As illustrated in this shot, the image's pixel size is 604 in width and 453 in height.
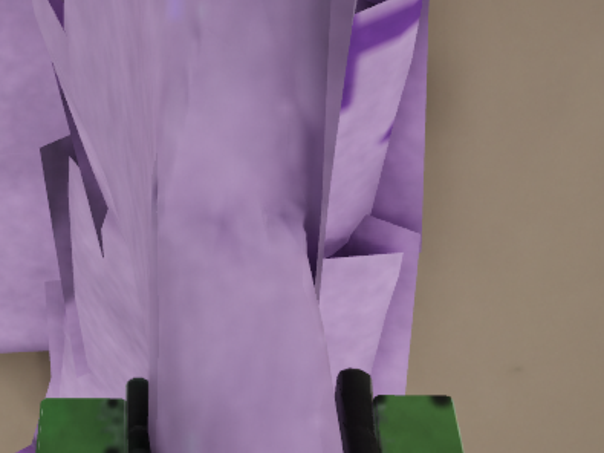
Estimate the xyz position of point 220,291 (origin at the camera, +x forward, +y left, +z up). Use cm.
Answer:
(8.5, 0.5, -0.4)

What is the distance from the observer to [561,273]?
373mm

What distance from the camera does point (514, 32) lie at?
32.2 cm

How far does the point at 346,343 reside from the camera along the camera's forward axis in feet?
1.047

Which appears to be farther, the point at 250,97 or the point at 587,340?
the point at 587,340

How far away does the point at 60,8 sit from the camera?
161 millimetres

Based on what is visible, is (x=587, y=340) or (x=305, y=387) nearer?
(x=305, y=387)

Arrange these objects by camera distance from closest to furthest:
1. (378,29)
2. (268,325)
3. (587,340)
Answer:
(268,325) → (378,29) → (587,340)

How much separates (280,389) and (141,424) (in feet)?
0.055

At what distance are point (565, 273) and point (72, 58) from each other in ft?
0.794

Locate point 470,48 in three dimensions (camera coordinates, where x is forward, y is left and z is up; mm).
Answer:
(324, -41, 44)

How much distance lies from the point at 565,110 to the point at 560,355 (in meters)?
0.088

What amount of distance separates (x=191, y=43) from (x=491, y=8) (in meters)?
0.237

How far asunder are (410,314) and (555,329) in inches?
3.41

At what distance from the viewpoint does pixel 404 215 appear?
303 millimetres

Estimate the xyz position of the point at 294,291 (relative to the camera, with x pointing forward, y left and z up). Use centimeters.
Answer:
(8.7, 0.1, -0.4)

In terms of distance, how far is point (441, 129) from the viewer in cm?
33.9

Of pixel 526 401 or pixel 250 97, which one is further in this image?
pixel 526 401

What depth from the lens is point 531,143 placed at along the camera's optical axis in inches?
13.53

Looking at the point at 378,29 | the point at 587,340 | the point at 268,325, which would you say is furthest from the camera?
the point at 587,340

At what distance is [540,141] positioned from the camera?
1.127ft

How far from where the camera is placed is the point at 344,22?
84 mm
